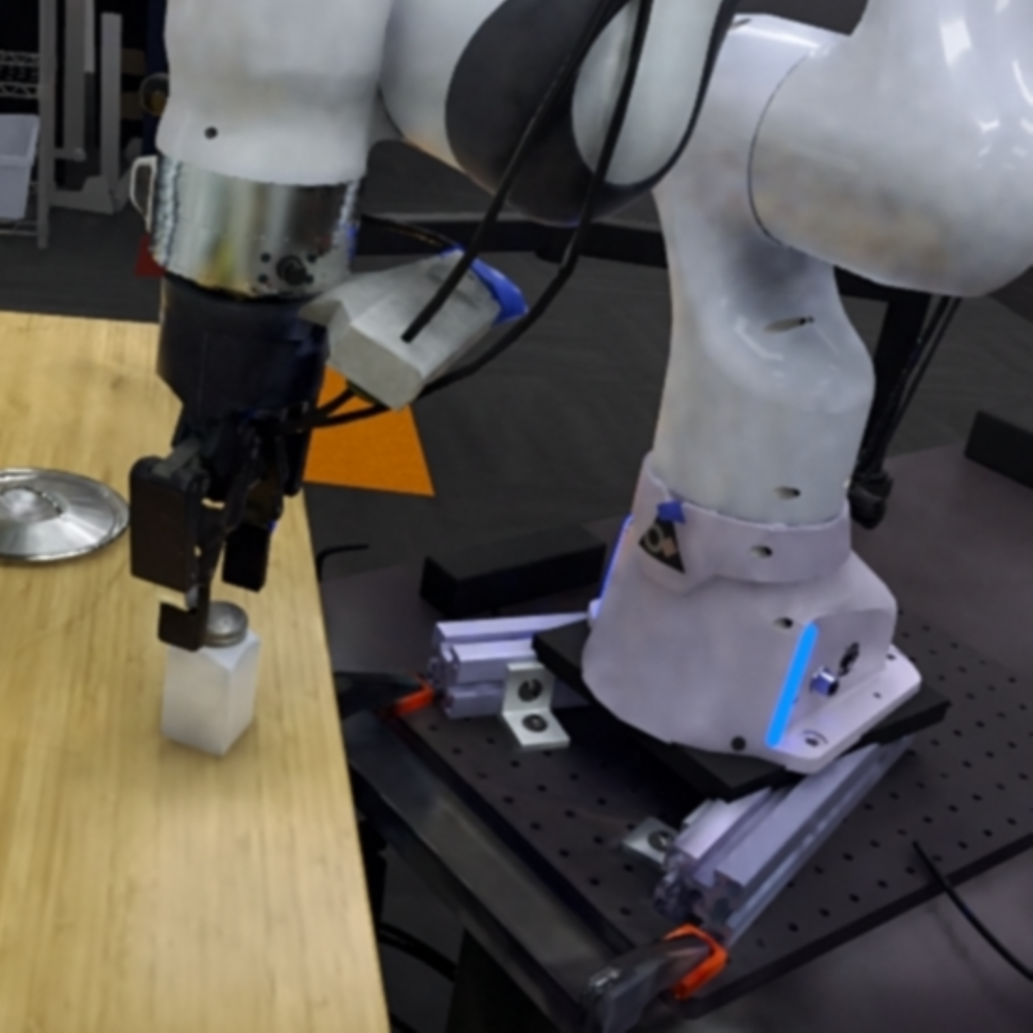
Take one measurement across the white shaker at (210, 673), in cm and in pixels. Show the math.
Real size ≈ 7.4 cm
Edges: (202, 749), (219, 601)
Size in the image = √((219 - 202)² + (749 - 601)²) = 149 px
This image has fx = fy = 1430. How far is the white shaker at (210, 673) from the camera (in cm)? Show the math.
Depth = focal length · real size / size in the image = 1430 · 7.4 / 149 = 71.0 cm
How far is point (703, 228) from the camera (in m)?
0.752
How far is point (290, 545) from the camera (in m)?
0.908
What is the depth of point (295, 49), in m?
0.541
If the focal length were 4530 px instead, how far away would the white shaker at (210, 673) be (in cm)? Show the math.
Depth = focal length · real size / size in the image = 4530 · 7.4 / 149 = 225.0 cm
